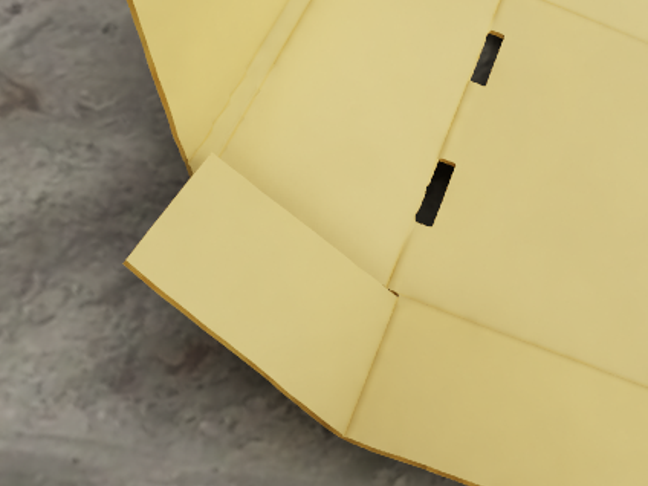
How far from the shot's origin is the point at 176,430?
17.3 centimetres

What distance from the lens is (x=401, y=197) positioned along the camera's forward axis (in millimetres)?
184

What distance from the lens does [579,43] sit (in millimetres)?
218

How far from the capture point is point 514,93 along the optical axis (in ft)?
0.675

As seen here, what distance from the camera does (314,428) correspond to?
17.4cm

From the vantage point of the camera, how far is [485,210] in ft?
0.609

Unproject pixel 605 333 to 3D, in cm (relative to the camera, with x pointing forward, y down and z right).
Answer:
(17.2, 1.9, 5.9)

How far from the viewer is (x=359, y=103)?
0.631 ft

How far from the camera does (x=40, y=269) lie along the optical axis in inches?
7.32

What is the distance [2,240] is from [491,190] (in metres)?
0.104

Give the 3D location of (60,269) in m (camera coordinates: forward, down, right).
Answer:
(0.186, 0.006, -0.053)

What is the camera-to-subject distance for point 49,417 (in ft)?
0.566

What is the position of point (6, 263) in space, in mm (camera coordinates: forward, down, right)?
(186, 5, -64)
